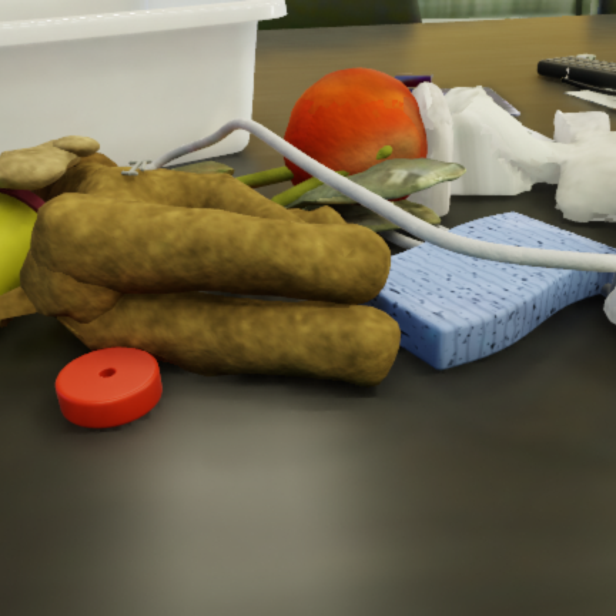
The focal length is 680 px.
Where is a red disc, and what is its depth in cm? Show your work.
Pixel: (83, 388)
Edge pixels: (58, 397), (160, 377)
Size in pixels = sqrt((160 - 58)**2 + (397 - 377)**2) = 104 px
Physical size ~ 3.3 cm
Depth = focal length * physical size / size in pixels = 680 * 3.3 / 104 = 21.6 cm
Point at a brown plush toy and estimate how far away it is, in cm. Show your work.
Pixel: (161, 223)
Edge pixels: (32, 229), (394, 319)
Size in pixels = sqrt((394 - 32)**2 + (319 - 229)**2) = 373 px
Physical size ~ 12.6 cm
Depth = focal length * physical size / size in pixels = 680 * 12.6 / 373 = 23.0 cm
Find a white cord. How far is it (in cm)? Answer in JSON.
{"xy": [402, 218], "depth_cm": 23.6}
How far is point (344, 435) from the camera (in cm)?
21.5
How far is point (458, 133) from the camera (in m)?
0.38
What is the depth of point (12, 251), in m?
0.28
